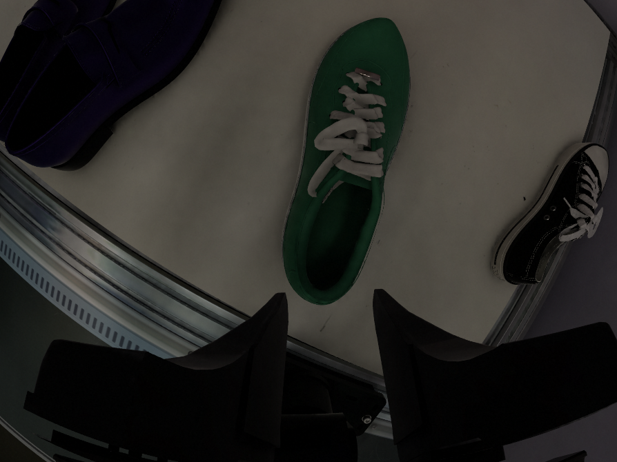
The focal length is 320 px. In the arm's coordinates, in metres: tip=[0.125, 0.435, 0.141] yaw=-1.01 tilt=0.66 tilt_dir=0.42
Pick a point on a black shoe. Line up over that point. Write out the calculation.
Black shoe: at (509, 265)
Where the gripper would land: (310, 234)
Gap right in the image ≈ 0.222 m
Gap up in the image ≈ -0.049 m
Image right, in the arm's axes = (cos(yaw), sin(yaw)) = (cos(-1.01), sin(-1.01)) = (0.532, -0.847)
Image up, in the arm's axes = (-sin(yaw), cos(yaw)) = (0.847, 0.532)
Move = gap right × image right + gap up × image up = 0.222 × (0.532, -0.847) + (-0.049) × (0.847, 0.532) = (0.077, -0.214) m
Target = tip + move = (0.125, 0.435) + (0.077, -0.214) = (0.202, 0.221) m
Distance to move = √(0.077² + (-0.214)²) = 0.227 m
Already lined up (within 0.02 m)? 0.227 ≥ 0.02, so no
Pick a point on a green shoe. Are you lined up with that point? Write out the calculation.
Green shoe: at (324, 143)
Where the gripper would land: (310, 234)
Gap right in the image ≈ 0.009 m
Gap up in the image ≈ 0.076 m
Image right, in the arm's axes = (cos(yaw), sin(yaw)) = (cos(-1.01), sin(-1.01)) = (0.532, -0.847)
Image up, in the arm's axes = (-sin(yaw), cos(yaw)) = (0.847, 0.532)
Move = gap right × image right + gap up × image up = 0.009 × (0.532, -0.847) + 0.076 × (0.847, 0.532) = (0.069, 0.033) m
Target = tip + move = (0.125, 0.435) + (0.069, 0.033) = (0.194, 0.468) m
Distance to move = √(0.069² + 0.033²) = 0.076 m
Lined up (within 0.02 m)? 0.076 ≥ 0.02, so no
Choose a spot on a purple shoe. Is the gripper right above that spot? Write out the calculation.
Purple shoe: at (139, 46)
Where the gripper would land: (310, 234)
Gap right in the image ≈ -0.159 m
Gap up in the image ≈ 0.192 m
Image right, in the arm's axes = (cos(yaw), sin(yaw)) = (cos(-1.01), sin(-1.01)) = (0.532, -0.847)
Image up, in the arm's axes = (-sin(yaw), cos(yaw)) = (0.847, 0.532)
Move = gap right × image right + gap up × image up = -0.159 × (0.532, -0.847) + 0.192 × (0.847, 0.532) = (0.078, 0.237) m
Target = tip + move = (0.125, 0.435) + (0.078, 0.237) = (0.203, 0.672) m
Distance to move = √(0.078² + 0.237²) = 0.250 m
Lined up (within 0.02 m)? 0.250 ≥ 0.02, so no
